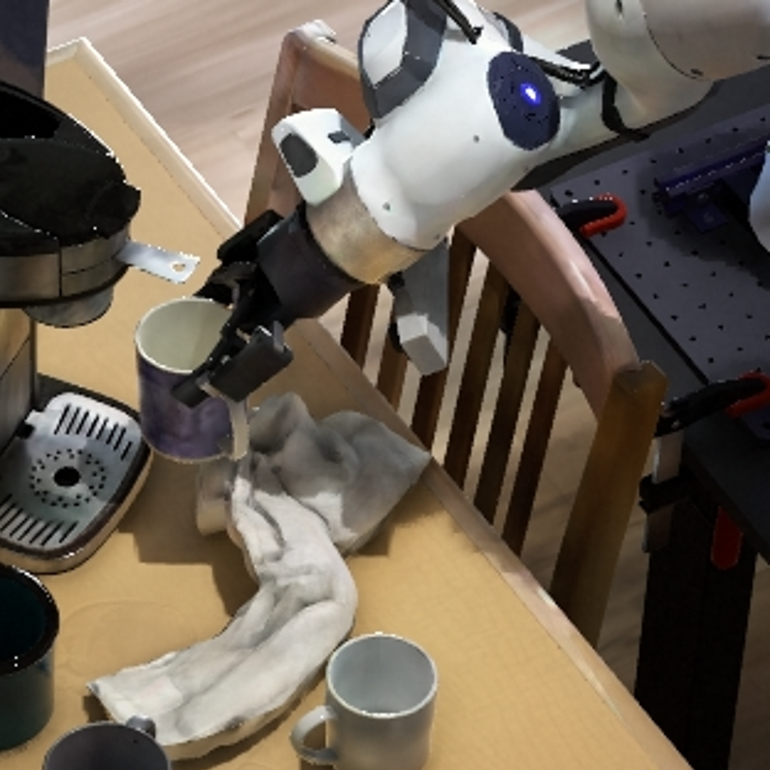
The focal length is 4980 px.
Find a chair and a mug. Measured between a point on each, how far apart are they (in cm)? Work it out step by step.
Chair: at (566, 294), depth ≈ 367.8 cm
Mug: at (366, 729), depth ≈ 342.0 cm
Offset across the image ≈ 34.6 cm
Depth offset = 367.8 - 342.0 = 25.8 cm
Straight-line distance = √(offset across the image² + depth offset²) = √(34.6² + 25.8²) = 43.2 cm
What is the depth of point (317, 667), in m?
3.516
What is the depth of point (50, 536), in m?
3.623
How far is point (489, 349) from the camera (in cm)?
381.0
